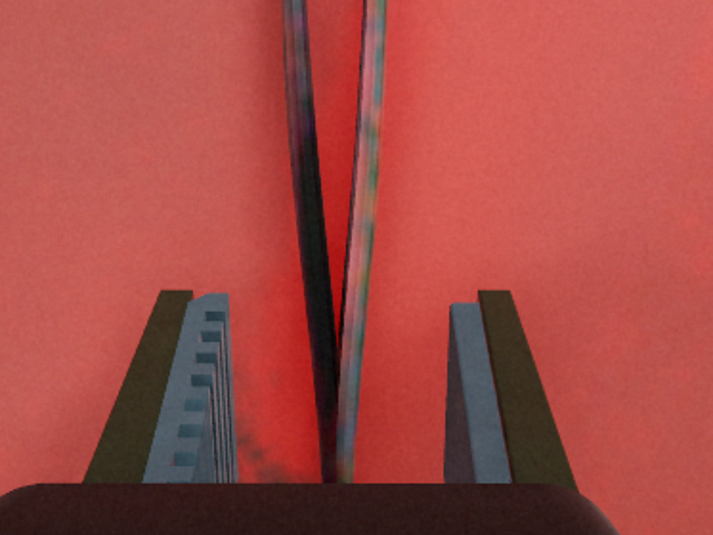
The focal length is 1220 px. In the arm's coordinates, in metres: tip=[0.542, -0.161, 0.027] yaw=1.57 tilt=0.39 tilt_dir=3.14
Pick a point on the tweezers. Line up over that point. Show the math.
Tweezers: at (308, 209)
Spot straight below the gripper: (338, 363)
Gap right in the image ~ -0.003 m
Gap up in the image ~ 0.019 m
Image right, in the arm's axes = (cos(yaw), sin(yaw)) = (cos(1.57), sin(1.57)) = (0.001, 1.000)
Image up, in the arm's axes = (-sin(yaw), cos(yaw)) = (-1.000, 0.001)
Move = gap right * image right + gap up * image up = -0.003 * (0.001, 1.000) + 0.019 * (-1.000, 0.001) = (-0.019, -0.003) m
Goal = tip + move = (0.542, -0.161) + (-0.019, -0.003) = (0.523, -0.164) m
Length of the move = sqrt((-0.019)**2 + (-0.003)**2) = 0.019 m
Lined up before moving (within 0.02 m)? 0.019 < 0.02, so yes
